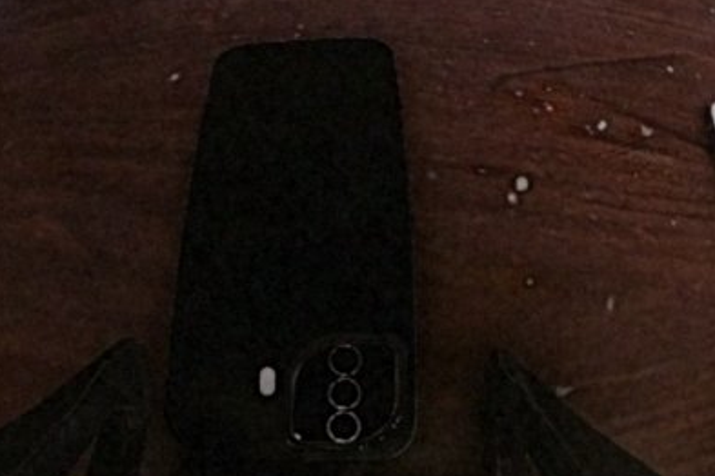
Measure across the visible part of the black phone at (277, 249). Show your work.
Real size ≈ 7.0 cm
Edges: (180, 249), (414, 249)
Size in pixels = 414 - 180 = 234 px
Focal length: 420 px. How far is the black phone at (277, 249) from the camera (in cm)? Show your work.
Depth = focal length × real size / size in pixels = 420 × 7.0 / 234 = 12.6 cm
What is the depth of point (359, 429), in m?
0.097
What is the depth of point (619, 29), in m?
0.158
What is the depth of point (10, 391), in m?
0.119
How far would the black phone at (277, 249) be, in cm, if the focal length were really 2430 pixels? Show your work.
Depth = focal length × real size / size in pixels = 2430 × 7.0 / 234 = 72.7 cm
